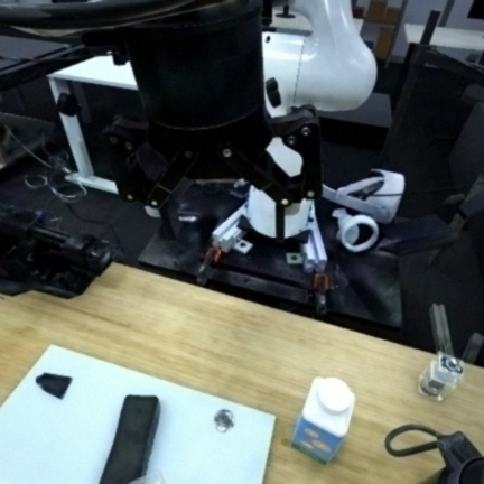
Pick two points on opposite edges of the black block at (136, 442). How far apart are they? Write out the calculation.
Actual span ≈ 5.1 cm
Edges: (115, 436), (152, 447)
Span in the image = sqrt((152 - 115)^2 + (447 - 436)^2) = 39 px
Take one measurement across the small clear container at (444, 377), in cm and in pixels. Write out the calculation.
Actual span ≈ 5.9 cm
Edges: (423, 369), (459, 384)
Span in the image = sqrt((459 - 423)^2 + (384 - 369)^2) = 39 px
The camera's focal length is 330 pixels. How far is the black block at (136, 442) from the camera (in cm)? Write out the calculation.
Distance from the camera = focal length * actual span / span in the image = 330 * 5.1 / 39 = 43.2 cm
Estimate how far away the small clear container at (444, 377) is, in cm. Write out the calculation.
Distance from the camera = focal length * actual span / span in the image = 330 * 5.9 / 39 = 49.9 cm
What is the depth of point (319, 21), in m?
0.51
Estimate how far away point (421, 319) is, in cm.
155.9
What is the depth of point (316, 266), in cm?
73.7
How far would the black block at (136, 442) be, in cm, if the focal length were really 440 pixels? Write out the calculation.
Distance from the camera = focal length * actual span / span in the image = 440 * 5.1 / 39 = 57.5 cm
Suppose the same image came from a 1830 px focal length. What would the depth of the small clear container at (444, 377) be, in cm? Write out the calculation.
Distance from the camera = focal length * actual span / span in the image = 1830 * 5.9 / 39 = 276.8 cm
